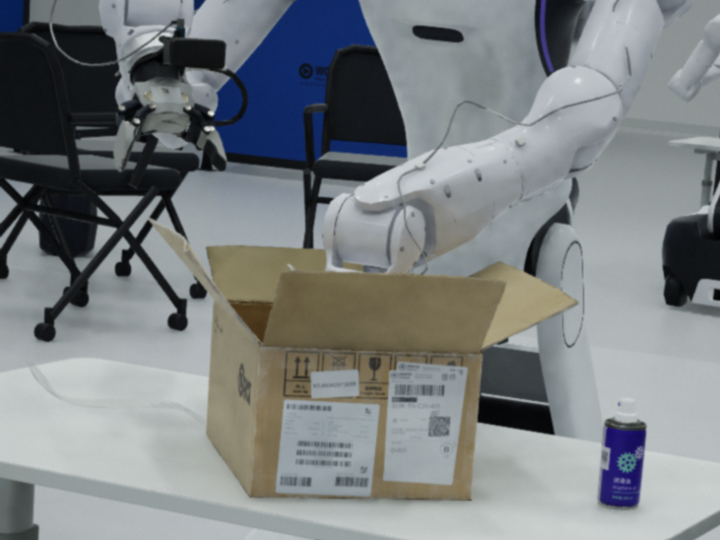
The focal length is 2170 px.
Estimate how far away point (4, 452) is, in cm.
234.5
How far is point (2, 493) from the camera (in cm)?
264.3
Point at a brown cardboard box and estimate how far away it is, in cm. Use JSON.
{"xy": [295, 387], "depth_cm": 222.0}
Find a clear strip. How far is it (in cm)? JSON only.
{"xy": [36, 375], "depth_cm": 267.0}
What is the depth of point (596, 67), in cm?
263.0
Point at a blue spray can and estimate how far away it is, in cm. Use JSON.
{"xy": [616, 492], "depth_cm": 231.1}
